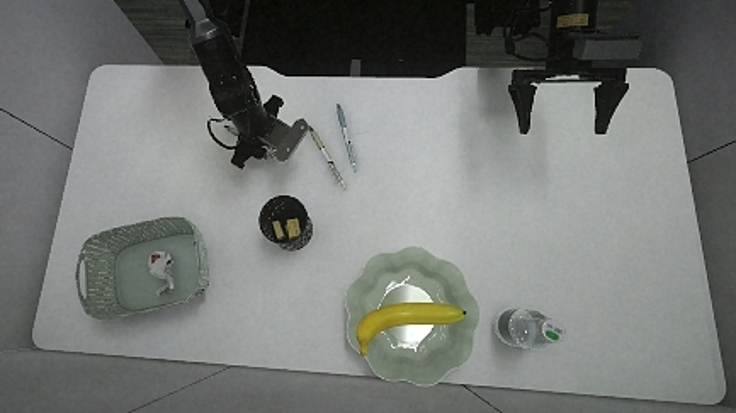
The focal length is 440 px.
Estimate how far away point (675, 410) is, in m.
0.637
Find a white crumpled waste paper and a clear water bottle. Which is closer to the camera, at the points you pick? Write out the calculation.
White crumpled waste paper: pixel (157, 264), depth ≈ 82.9 cm
Clear water bottle: pixel (526, 323), depth ≈ 63.2 cm
Compare the depths: 63.2 < 82.9
Closer to the camera: clear water bottle
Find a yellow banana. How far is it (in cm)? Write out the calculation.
Pixel: (418, 310)
Edge pixels: (357, 337), (448, 304)
Apparent size = √((448 − 357)² + (337 − 304)²) = 97 px
Actual size ≈ 16.3 cm
Depth = focal length × actual size ÷ apparent size = 440 × 16.3 ÷ 97 = 73.9 cm
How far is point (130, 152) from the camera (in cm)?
92.0
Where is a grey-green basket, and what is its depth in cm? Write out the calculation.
Pixel: (130, 293)
Edge pixels: (131, 224), (150, 310)
Apparent size = √((150 − 131)² + (310 − 224)²) = 88 px
Actual size ≈ 16.7 cm
Depth = focal length × actual size ÷ apparent size = 440 × 16.7 ÷ 88 = 83.5 cm
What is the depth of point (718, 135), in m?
0.738
